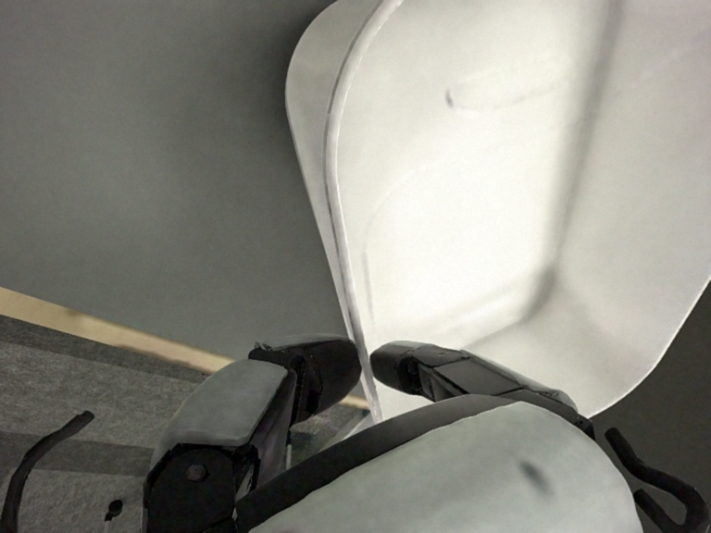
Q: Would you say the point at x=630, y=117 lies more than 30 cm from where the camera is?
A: No.
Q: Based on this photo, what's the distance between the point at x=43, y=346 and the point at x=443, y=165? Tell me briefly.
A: Just about 137.4 cm.
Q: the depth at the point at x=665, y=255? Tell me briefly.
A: Somewhere near 23.0 cm.
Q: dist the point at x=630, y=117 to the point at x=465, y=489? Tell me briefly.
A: They're about 23.9 cm apart.
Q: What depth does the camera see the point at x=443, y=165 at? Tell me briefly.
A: Around 21.8 cm.
